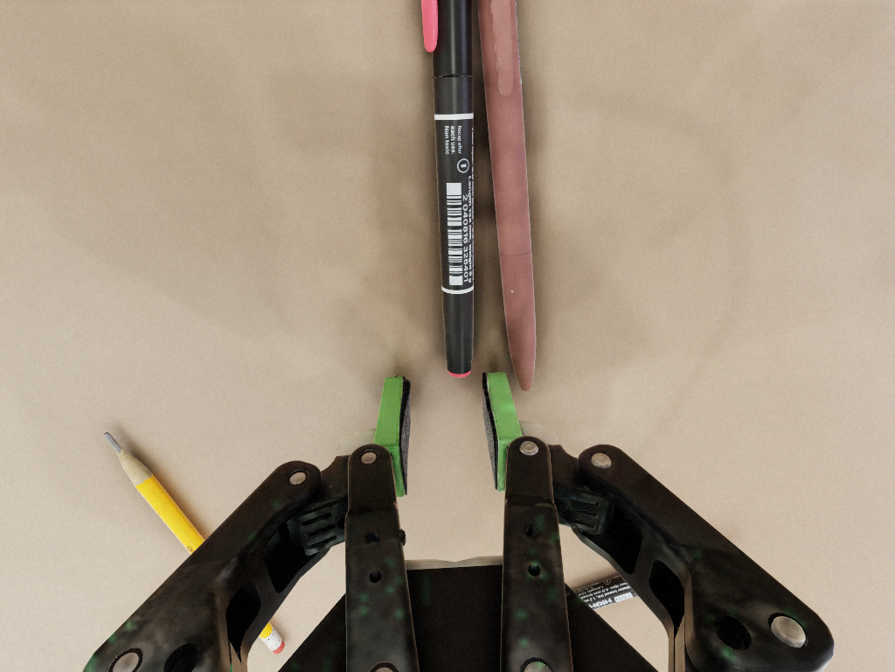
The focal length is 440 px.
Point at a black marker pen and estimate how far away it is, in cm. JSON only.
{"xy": [458, 150], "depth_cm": 12.1}
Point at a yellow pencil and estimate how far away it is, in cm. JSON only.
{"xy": [140, 479], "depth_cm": 18.2}
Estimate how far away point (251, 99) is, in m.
0.123
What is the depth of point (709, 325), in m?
0.161
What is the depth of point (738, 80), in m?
0.124
